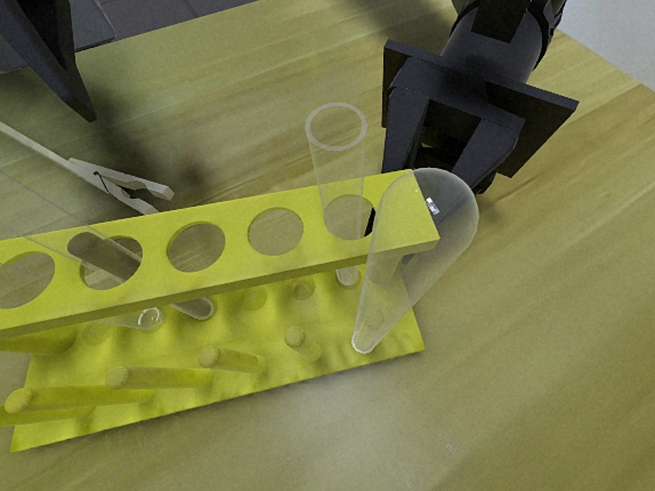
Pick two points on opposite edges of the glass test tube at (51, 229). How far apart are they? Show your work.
Physical size ≈ 1.3 cm
Opposite edges: (42, 245), (64, 210)
Size in the image = √((64 - 42)² + (245 - 210)²) = 41 px
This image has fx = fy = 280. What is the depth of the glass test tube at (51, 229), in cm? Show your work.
Distance = focal length × physical size / size in the image = 280 × 1.3 / 41 = 8.9 cm
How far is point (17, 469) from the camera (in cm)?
15.3
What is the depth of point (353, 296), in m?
0.18
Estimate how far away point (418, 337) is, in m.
0.17
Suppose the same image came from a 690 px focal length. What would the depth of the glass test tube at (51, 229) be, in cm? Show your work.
Distance = focal length × physical size / size in the image = 690 × 1.3 / 41 = 21.9 cm
